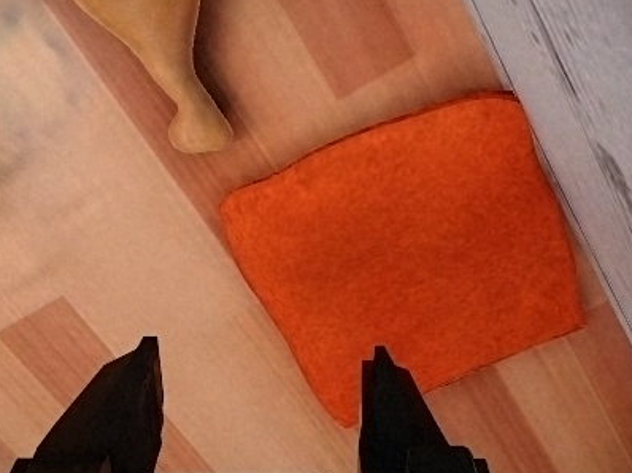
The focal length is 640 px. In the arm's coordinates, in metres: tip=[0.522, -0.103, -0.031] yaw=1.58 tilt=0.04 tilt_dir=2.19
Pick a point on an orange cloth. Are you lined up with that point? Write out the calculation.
Orange cloth: at (375, 253)
Going straight down, the gripper lands at: (265, 255)
Gap right in the image ≈ 0.037 m
Gap up in the image ≈ 0.000 m
Image right, in the arm's axes = (cos(yaw), sin(yaw)) = (cos(1.58), sin(1.58)) = (-0.009, 1.000)
Image up, in the arm's axes = (-sin(yaw), cos(yaw)) = (-1.000, -0.009)
Move = gap right × image right + gap up × image up = 0.037 × (-0.009, 1.000) + 0.000 × (-1.000, -0.009) = (0.000, 0.037) m
New position = tip + move = (0.522, -0.103) + (0.000, 0.037) = (0.522, -0.066) m
Distance to move = √(0.000² + 0.037²) = 0.037 m
Lined up (within 0.02 m)? 0.037 ≥ 0.02, so no
